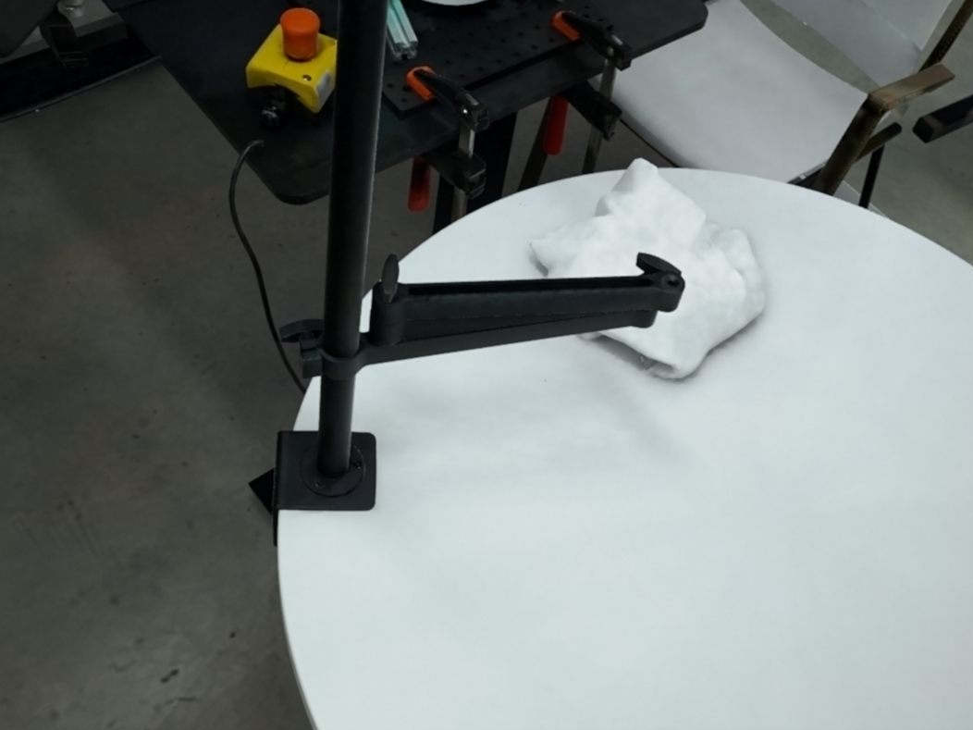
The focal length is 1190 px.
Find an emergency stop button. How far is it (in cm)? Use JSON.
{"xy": [299, 63], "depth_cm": 117.4}
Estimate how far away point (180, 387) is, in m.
1.879
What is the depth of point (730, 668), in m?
1.016
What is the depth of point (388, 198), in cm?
221.5
